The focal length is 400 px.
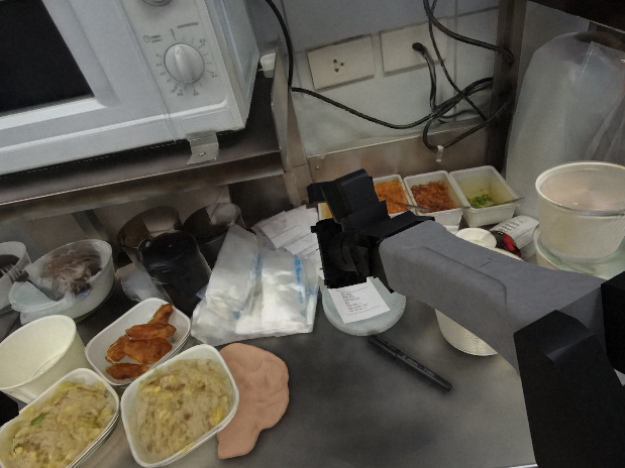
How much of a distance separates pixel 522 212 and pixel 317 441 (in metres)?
0.53

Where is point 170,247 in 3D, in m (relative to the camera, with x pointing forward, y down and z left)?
(0.673, 0.023, 0.236)

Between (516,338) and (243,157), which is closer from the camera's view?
(516,338)

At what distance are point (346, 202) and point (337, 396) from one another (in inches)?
11.40

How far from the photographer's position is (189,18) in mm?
395

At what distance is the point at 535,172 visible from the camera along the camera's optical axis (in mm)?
685

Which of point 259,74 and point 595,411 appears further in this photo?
point 259,74

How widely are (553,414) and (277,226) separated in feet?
2.05

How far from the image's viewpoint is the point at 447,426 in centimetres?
51.5

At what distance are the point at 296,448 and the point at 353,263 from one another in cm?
27.3

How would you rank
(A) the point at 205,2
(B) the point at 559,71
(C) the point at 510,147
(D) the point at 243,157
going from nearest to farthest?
1. (A) the point at 205,2
2. (D) the point at 243,157
3. (B) the point at 559,71
4. (C) the point at 510,147

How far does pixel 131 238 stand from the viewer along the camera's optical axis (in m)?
0.84

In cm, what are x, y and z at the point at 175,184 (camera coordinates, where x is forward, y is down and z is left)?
(47.0, -5.8, 15.9)

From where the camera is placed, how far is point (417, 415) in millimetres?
533

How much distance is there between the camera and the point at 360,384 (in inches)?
22.87

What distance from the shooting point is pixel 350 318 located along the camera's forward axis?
2.071 ft

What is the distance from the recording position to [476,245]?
1.054ft
